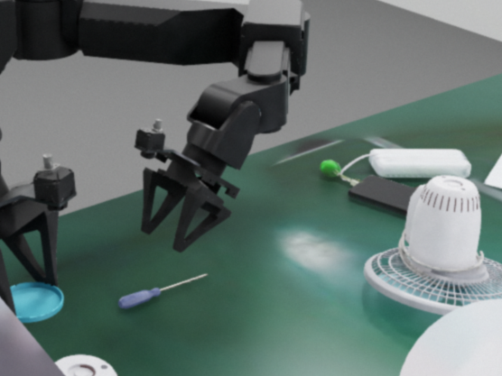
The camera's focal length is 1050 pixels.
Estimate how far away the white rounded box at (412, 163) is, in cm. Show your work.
True size ≈ 16.2 cm
Opposite edges: (370, 163), (470, 163)
Size in pixels = 470 − 370 = 100 px
Distance = focal length × true size / size in pixels = 1050 × 16.2 / 100 = 170.1 cm
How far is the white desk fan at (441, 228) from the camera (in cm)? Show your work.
True size ≈ 11.9 cm
Opposite edges: (439, 267), (446, 175)
Size in pixels = √((446 − 439)² + (267 − 175)²) = 92 px
Distance = focal length × true size / size in pixels = 1050 × 11.9 / 92 = 135.8 cm
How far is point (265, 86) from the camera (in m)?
1.282
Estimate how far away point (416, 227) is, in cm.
133.7
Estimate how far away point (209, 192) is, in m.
1.232
